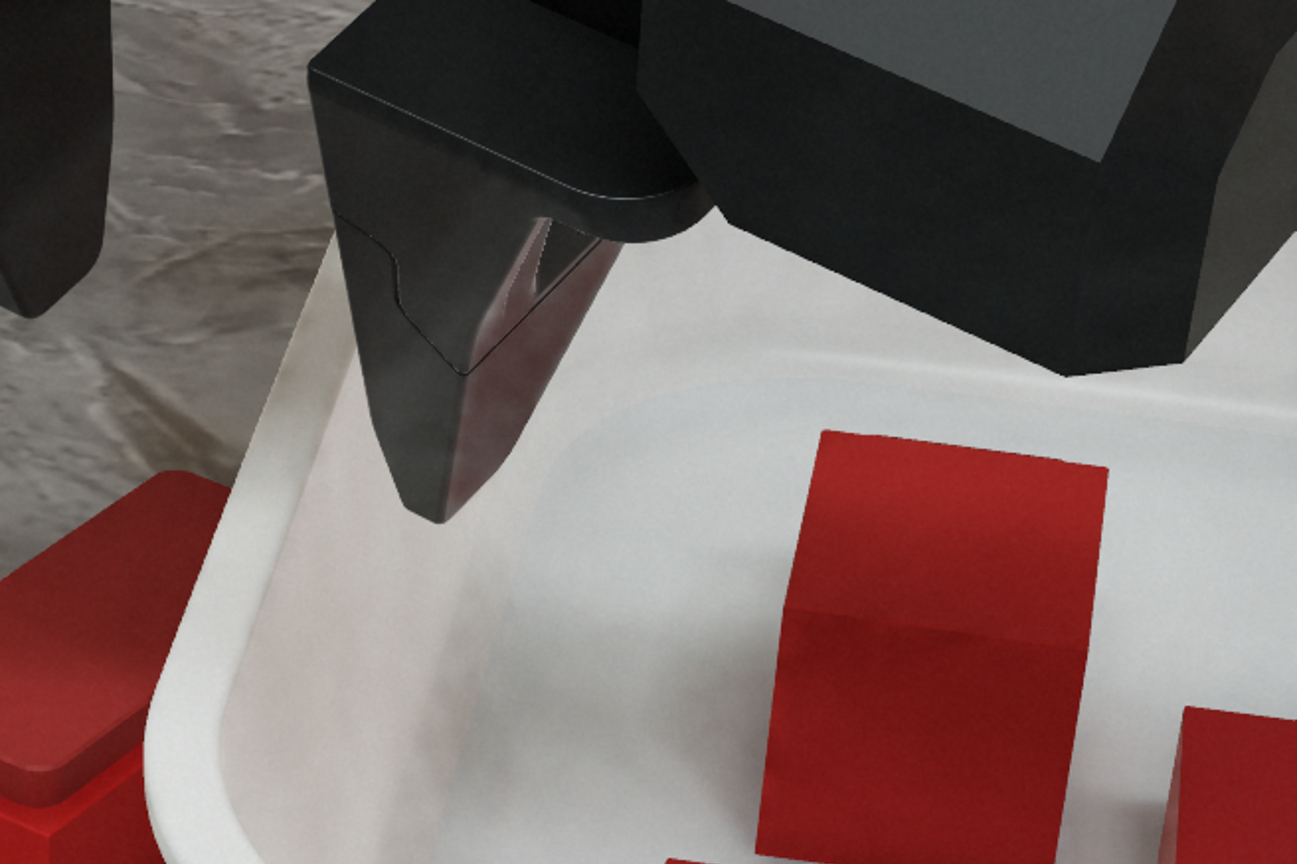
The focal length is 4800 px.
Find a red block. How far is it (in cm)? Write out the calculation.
Location: (977, 661)
Opposite edges: (779, 639), (1083, 680)
Apparent size = √((1083 - 779)² + (680 - 639)²) = 307 px
Actual size ≈ 3.2 cm
Distance from the camera = focal length · actual size / apparent size = 4800 · 3.2 / 307 = 50.0 cm
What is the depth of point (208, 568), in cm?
43.8
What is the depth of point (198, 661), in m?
0.42
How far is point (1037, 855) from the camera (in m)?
0.51
